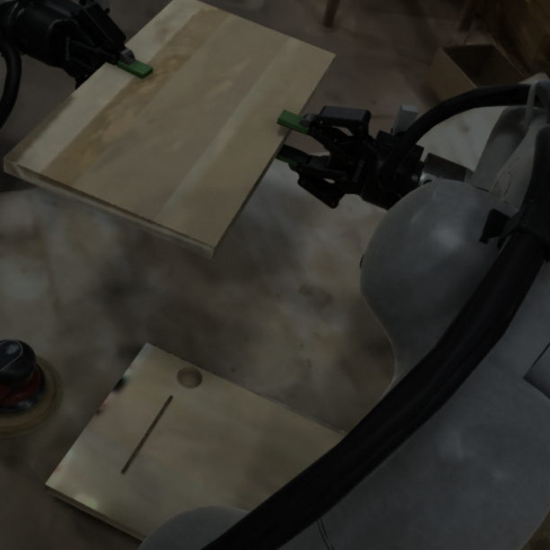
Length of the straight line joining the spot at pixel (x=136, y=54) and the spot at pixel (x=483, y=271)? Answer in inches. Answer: 27.7
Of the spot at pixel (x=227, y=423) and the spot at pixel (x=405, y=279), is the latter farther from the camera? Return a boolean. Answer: false
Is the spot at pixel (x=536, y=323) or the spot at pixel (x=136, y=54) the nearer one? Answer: spot at pixel (x=536, y=323)
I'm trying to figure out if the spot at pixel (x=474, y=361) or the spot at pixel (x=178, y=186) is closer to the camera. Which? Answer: spot at pixel (x=474, y=361)
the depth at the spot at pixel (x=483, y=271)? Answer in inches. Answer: 17.2
